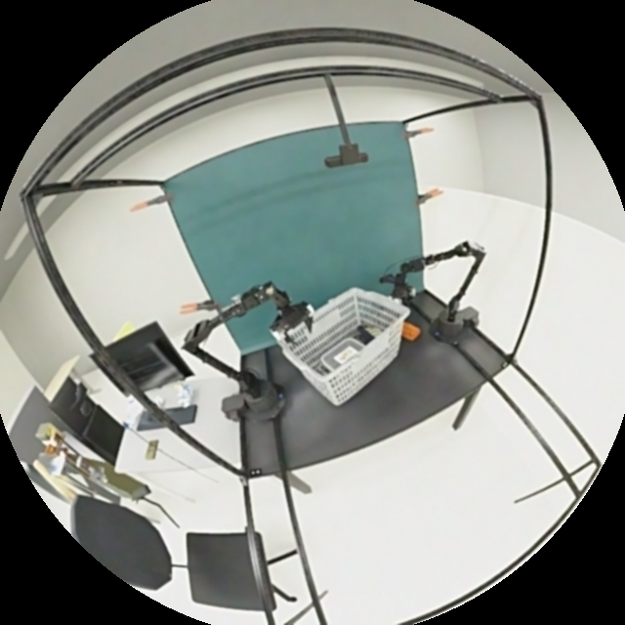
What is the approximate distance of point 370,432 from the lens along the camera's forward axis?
715 millimetres

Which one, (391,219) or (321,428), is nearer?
(321,428)

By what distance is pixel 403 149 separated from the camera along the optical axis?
0.865 m

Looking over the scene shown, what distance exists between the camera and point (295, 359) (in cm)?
76.3

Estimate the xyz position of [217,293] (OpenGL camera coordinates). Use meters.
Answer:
(-0.471, 0.094, -1.050)

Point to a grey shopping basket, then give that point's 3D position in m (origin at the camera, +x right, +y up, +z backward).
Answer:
[374, 351], at (0.224, -0.139, -0.787)

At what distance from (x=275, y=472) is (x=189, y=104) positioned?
1.032 metres

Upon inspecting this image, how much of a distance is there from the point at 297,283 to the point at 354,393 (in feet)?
1.933

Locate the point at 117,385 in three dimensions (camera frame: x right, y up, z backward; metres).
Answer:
(-1.312, -0.490, -1.070)

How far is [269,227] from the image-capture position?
95.1 cm

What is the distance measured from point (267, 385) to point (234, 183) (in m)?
0.866

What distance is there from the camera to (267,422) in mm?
854

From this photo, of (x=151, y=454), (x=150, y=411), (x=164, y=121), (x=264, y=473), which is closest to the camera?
(x=164, y=121)

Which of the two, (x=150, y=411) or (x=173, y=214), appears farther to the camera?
(x=173, y=214)

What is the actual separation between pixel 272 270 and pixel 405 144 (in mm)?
948

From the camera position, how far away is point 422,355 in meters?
0.927

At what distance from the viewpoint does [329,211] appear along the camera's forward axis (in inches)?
38.35

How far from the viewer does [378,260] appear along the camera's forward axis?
115.4cm
